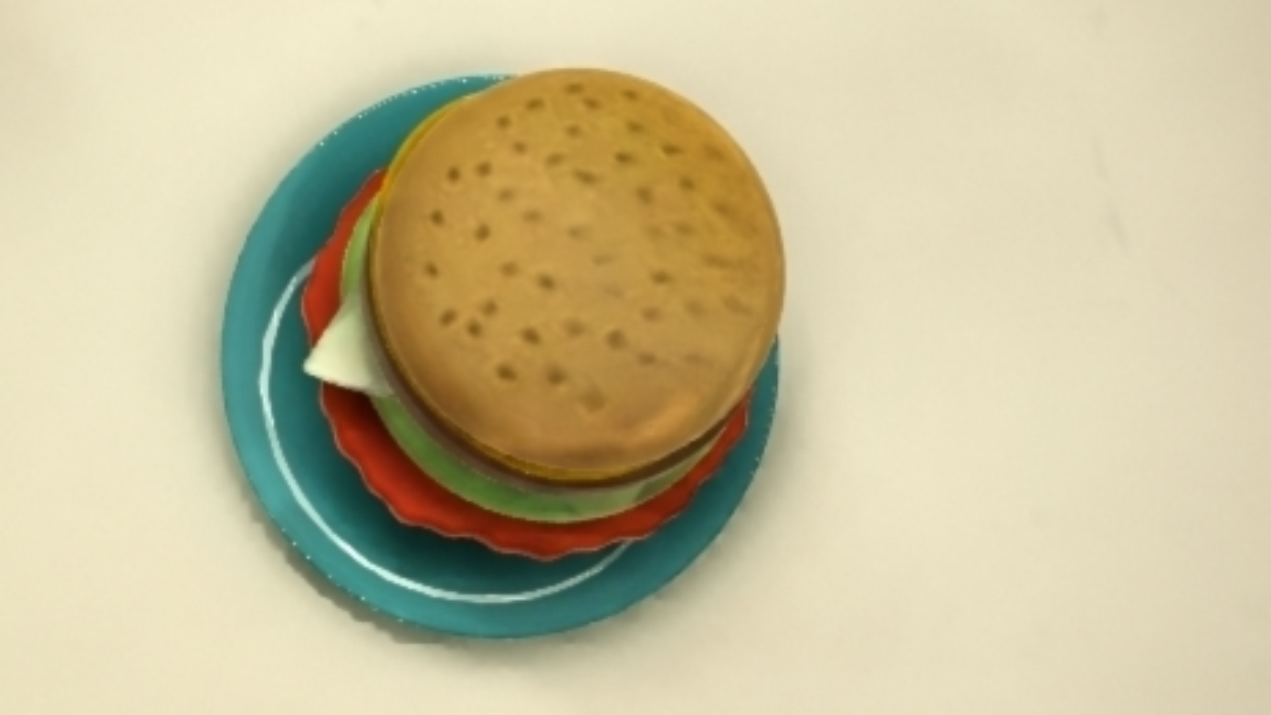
<question>Hey, how wide's the toy hamburger near x=557, y=245? No need to be exact. Tell me briefly.</question>
<answer>Probably around 0.07 m.</answer>
